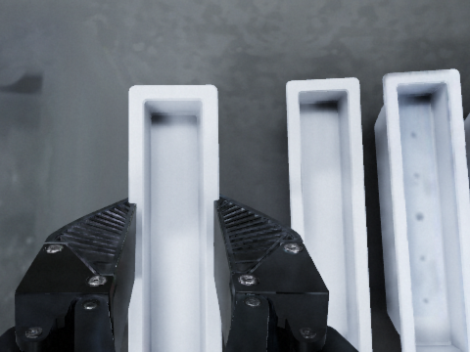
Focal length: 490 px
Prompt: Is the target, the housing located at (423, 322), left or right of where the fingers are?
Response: right

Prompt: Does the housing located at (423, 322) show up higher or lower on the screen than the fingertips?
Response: lower

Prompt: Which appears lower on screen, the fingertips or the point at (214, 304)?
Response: the point at (214, 304)

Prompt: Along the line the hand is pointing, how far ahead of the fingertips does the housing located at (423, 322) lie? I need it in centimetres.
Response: roughly 2.5 centimetres

